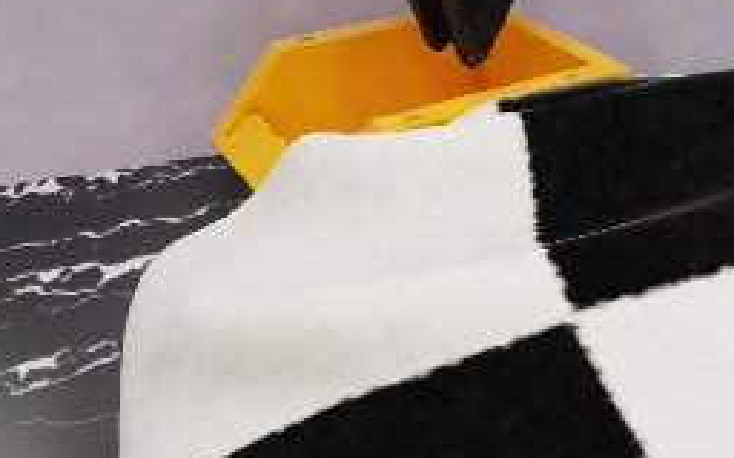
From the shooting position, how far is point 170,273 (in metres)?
0.306

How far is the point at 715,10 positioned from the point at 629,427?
0.573 meters

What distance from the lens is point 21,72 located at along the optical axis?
1.846ft

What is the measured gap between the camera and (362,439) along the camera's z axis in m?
0.194

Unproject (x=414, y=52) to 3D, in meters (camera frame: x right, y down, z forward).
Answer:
(0.026, -0.099, 0.519)

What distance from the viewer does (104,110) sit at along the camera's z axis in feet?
1.926

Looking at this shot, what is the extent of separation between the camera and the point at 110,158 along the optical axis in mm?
605

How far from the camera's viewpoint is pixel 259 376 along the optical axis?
0.726 ft

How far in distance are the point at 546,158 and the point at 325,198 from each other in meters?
0.064

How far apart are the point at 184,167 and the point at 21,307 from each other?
13.6 centimetres

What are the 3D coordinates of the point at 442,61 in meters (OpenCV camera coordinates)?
(0.043, -0.096, 0.532)

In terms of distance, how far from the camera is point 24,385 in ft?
1.266

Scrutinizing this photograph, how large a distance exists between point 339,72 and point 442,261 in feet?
0.955

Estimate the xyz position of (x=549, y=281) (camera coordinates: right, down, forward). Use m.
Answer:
(0.036, 0.010, 0.189)

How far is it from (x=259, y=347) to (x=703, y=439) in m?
0.101

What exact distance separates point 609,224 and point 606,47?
18.65 inches

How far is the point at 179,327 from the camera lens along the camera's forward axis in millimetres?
245

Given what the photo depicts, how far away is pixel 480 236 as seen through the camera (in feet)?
0.753
